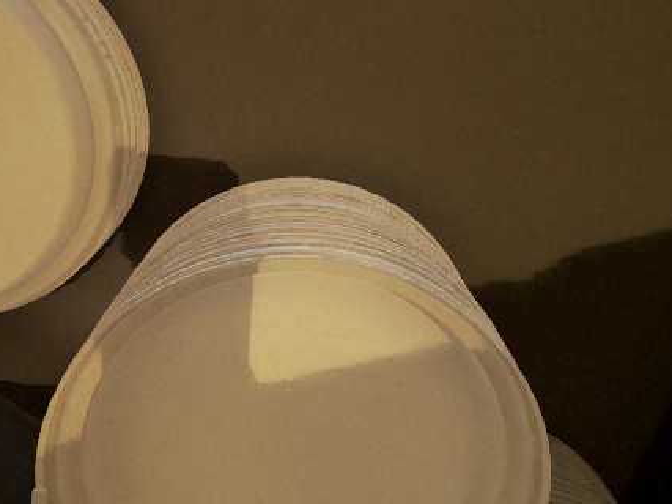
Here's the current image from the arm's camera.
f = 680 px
| range to the surface at 222,350 | 13.1 centimeters |
| viewer distance to the surface at 101,199 | 15.3 centimeters |
| distance camera to the surface at 104,418 | 13.4 centimeters |
| the surface at 454,407 distance from lens | 13.8 centimeters |
| 3D distance between the surface at 348,394 and the surface at 104,418 | 4.9 centimeters |
| the surface at 71,81–the surface at 222,350 distance | 6.4 centimeters |
